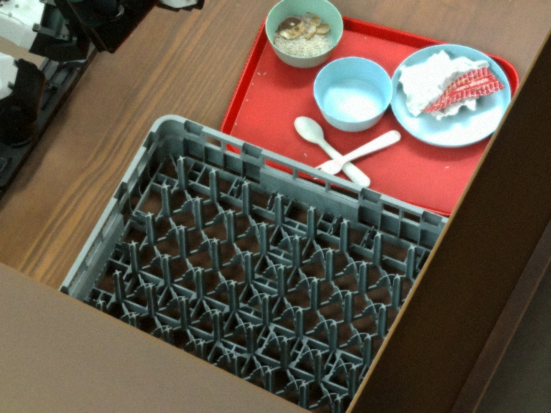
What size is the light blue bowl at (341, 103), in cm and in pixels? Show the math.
True size ≈ 11.9 cm
Edge pixels: (334, 126), (368, 59)
Size in the image = sqrt((368 - 334)^2 + (126 - 59)^2) = 75 px
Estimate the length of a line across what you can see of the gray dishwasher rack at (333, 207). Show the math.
True size ≈ 44.5 cm
Edge pixels: (116, 188), (388, 319)
Size in the image = sqrt((388 - 116)^2 + (319 - 188)^2) = 302 px
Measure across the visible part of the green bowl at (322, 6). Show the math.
True size ≈ 11.6 cm
Edge pixels: (266, 34), (342, 34)
Size in the image = 342 - 266 = 76 px
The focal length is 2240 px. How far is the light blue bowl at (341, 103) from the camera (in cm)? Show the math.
Distance from the camera = focal length * true size / size in the image = 2240 * 11.9 / 75 = 355.4 cm
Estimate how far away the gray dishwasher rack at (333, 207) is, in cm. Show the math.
Distance from the camera = focal length * true size / size in the image = 2240 * 44.5 / 302 = 330.1 cm
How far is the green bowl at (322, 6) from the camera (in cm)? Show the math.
Distance from the camera = focal length * true size / size in the image = 2240 * 11.6 / 76 = 341.9 cm
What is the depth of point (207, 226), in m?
3.317
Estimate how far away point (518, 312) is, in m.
3.252
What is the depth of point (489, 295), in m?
3.018
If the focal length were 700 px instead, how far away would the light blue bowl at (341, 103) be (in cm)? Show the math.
Distance from the camera = focal length * true size / size in the image = 700 * 11.9 / 75 = 111.1 cm
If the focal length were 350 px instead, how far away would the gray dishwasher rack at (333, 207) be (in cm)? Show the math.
Distance from the camera = focal length * true size / size in the image = 350 * 44.5 / 302 = 51.6 cm
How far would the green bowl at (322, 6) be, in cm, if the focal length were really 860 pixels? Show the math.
Distance from the camera = focal length * true size / size in the image = 860 * 11.6 / 76 = 131.3 cm
